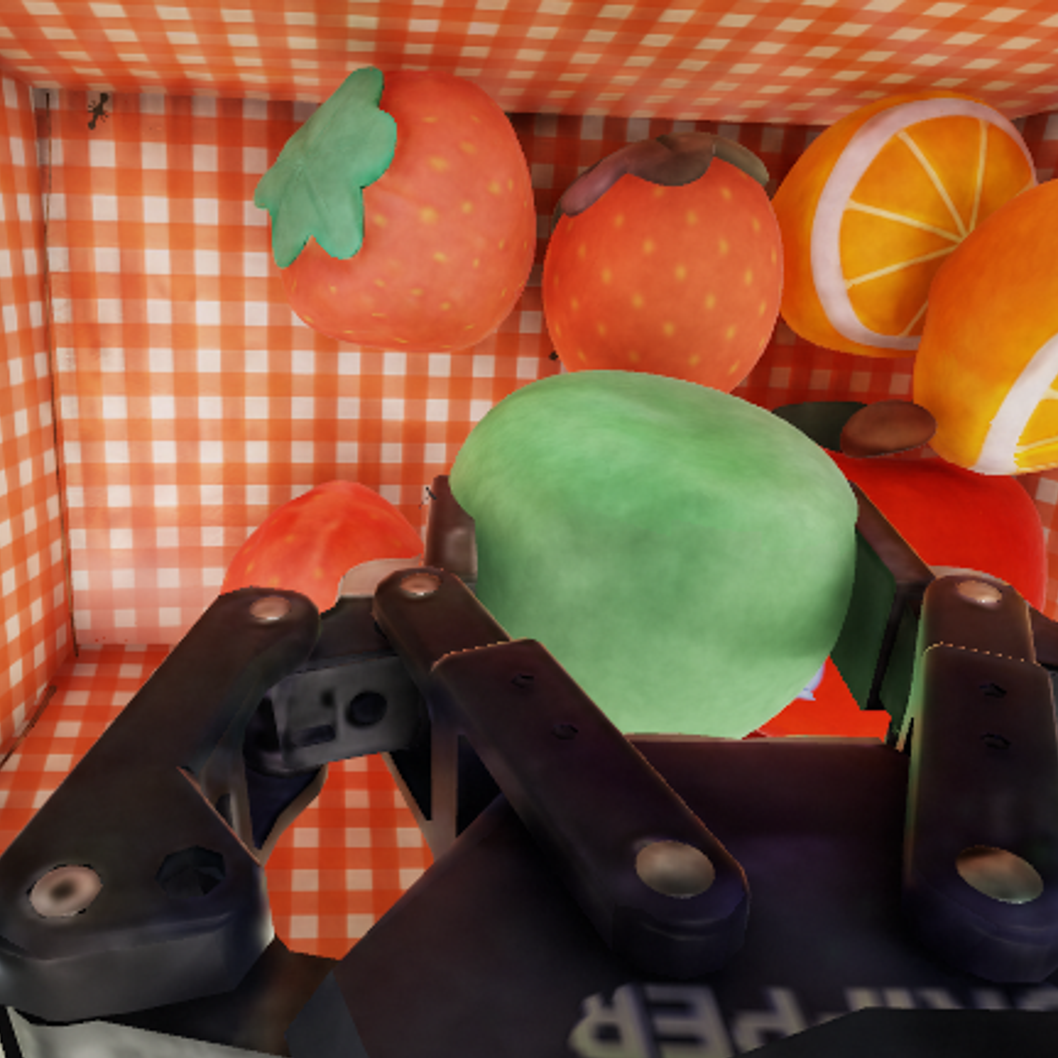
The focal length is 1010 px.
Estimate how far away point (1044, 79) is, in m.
0.197
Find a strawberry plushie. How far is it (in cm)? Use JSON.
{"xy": [420, 224], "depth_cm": 18.1}
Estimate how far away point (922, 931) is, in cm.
7.9
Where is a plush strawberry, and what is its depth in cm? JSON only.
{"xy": [667, 228], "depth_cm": 19.2}
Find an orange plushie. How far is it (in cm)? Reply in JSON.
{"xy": [1010, 385], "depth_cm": 18.0}
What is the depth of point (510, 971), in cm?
7.9
